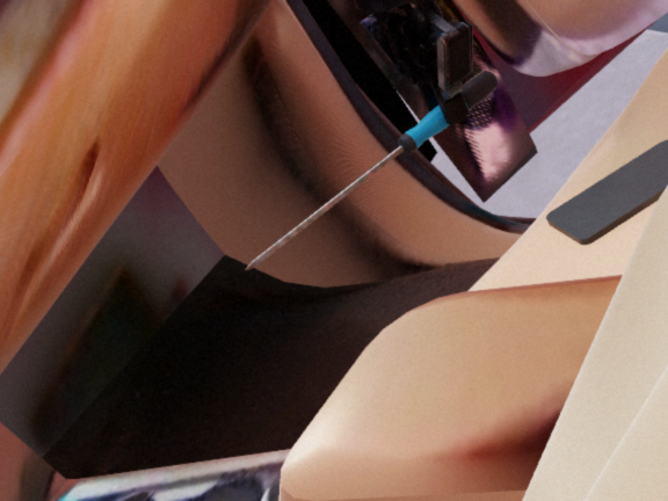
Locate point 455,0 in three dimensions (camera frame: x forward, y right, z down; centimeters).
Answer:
(284.7, 12.2, -25.2)

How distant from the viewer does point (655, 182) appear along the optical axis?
2181 mm

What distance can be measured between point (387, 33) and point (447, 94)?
0.07 metres

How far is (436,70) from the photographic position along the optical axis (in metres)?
2.41

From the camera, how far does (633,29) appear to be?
2890 millimetres

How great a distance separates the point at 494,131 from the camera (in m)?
2.97

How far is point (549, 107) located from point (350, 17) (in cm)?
25.9

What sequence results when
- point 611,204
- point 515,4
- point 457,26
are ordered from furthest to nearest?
point 515,4
point 457,26
point 611,204

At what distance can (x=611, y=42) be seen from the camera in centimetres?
288.3

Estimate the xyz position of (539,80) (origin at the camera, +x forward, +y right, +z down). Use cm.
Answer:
(301.1, 22.0, -18.1)

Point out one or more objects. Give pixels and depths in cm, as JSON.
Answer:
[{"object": "dark grey rectangular slab", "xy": [611, 200], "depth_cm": 218.8}, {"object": "blue handled screwdriver", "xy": [429, 129], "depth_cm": 243.2}]

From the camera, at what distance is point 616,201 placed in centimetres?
218.4

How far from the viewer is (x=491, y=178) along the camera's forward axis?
3.02 m

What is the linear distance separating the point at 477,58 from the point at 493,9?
0.220ft

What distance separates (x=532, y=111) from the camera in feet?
9.90

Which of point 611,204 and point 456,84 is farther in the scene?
point 456,84

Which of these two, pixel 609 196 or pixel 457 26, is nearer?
pixel 609 196

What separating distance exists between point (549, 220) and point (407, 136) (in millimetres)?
257
